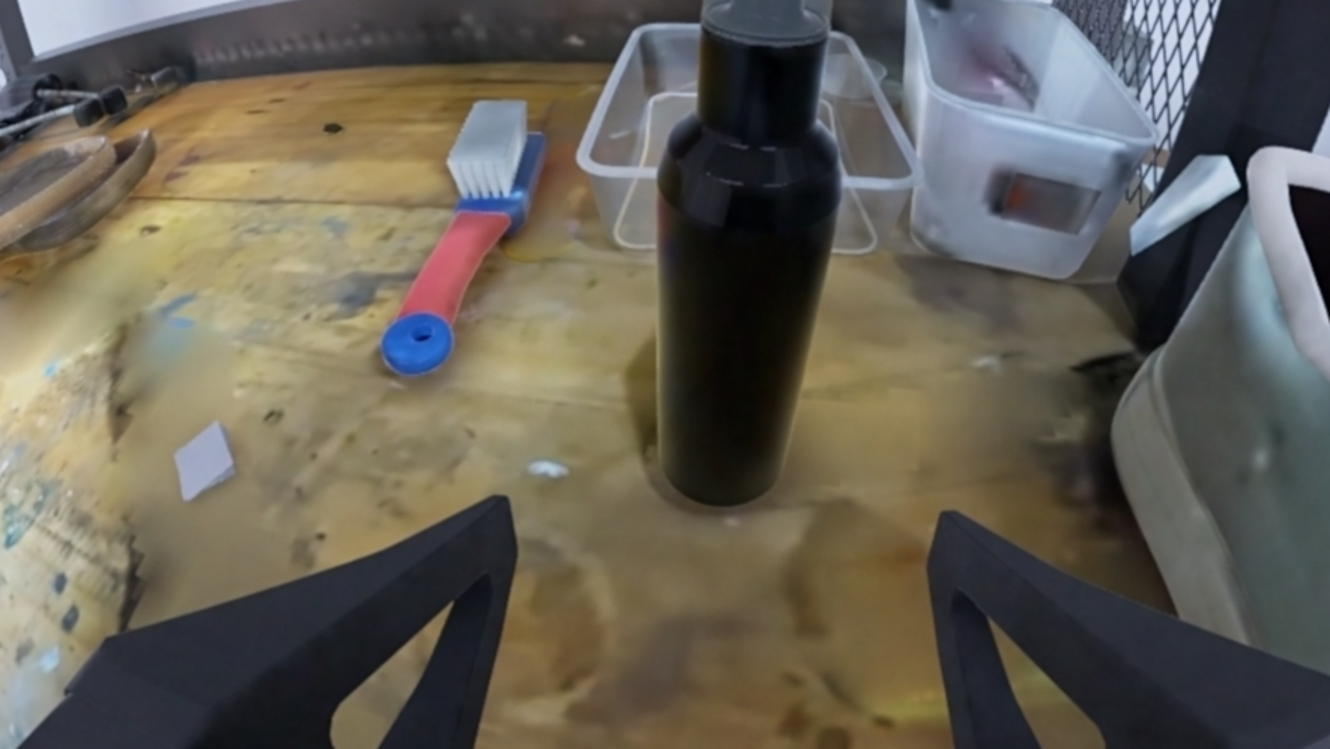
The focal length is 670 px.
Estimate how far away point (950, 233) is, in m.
0.248
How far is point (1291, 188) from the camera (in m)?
0.131
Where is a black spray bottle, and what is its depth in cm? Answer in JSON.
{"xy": [711, 238], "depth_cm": 11.5}
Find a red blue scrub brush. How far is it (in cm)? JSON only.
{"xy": [496, 128], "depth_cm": 27.4}
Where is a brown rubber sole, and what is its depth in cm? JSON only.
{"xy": [48, 182], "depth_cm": 26.9}
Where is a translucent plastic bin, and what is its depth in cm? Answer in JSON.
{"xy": [1010, 112], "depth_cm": 19.9}
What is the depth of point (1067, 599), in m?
0.067
